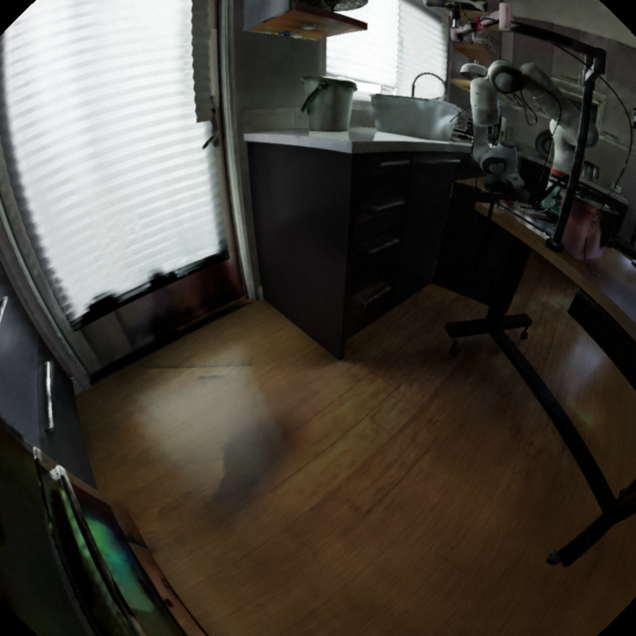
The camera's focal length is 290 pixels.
pixel 400,188 distance from viewpoint (cm)	98
spatial distance the white plastic dish tub at 434,117 to the drawer at 377,303 (cm)	86
line length pixel 375,483 to pixel 451,245 (cm)	122
depth reading for the drawer at 377,303 (cm)	129
the white plastic dish tub at 434,117 depth (cm)	92
farthest of pixel 375,483 and pixel 501,397	pixel 501,397
